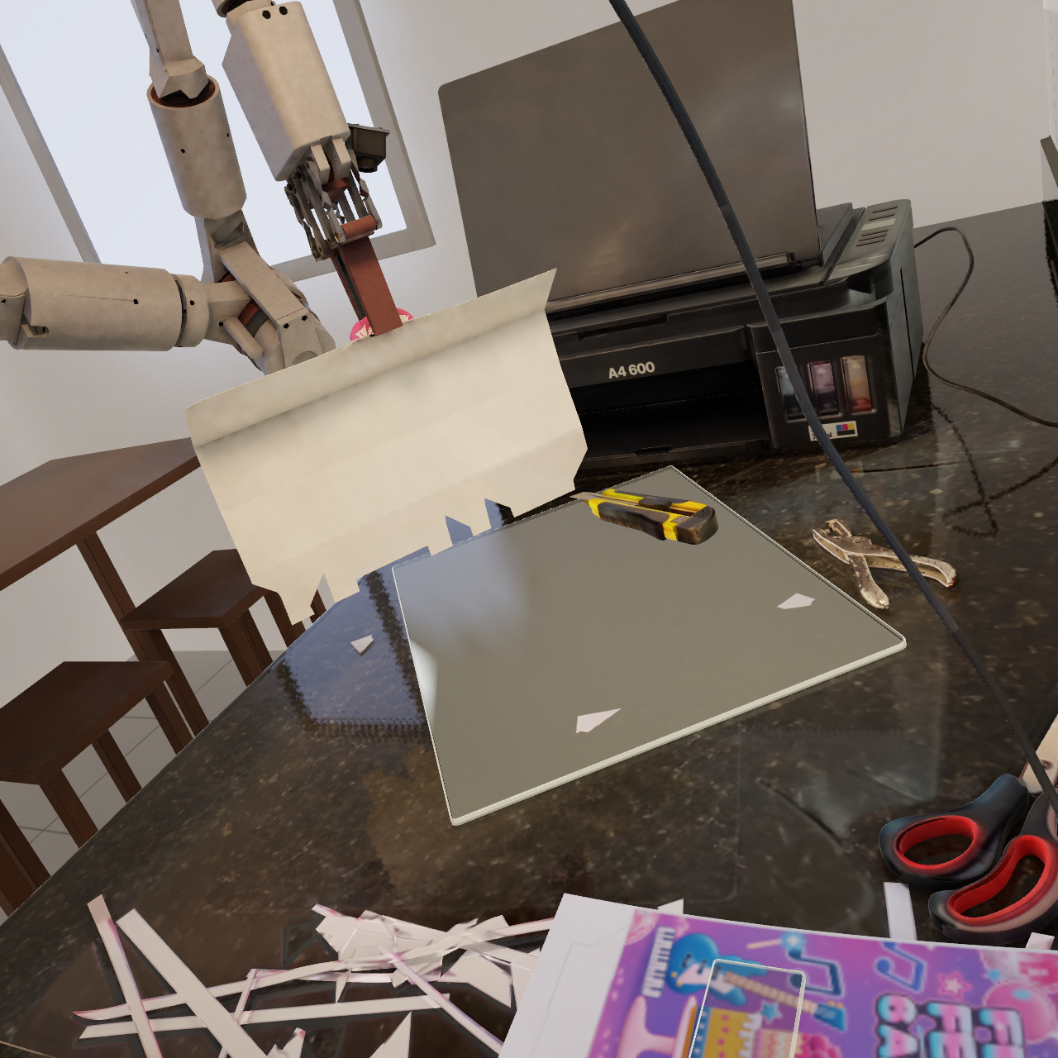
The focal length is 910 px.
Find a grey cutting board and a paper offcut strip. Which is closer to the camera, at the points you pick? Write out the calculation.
Grey cutting board: pixel (542, 646), depth ~ 68.9 cm
Paper offcut strip: pixel (350, 963), depth ~ 46.1 cm
Comparison: 46.1 < 68.9
Answer: paper offcut strip
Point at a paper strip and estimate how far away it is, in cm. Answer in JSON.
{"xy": [138, 1016], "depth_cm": 47.2}
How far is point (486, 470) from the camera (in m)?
0.730
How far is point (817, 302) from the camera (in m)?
0.814
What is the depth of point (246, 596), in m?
2.155
